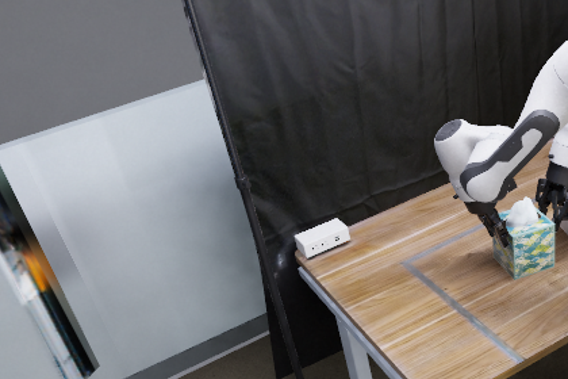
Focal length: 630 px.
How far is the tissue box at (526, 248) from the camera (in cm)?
155.5
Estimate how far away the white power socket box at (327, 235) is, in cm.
178.7
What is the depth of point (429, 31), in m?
1.750
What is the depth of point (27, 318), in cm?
234.3
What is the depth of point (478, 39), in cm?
184.2
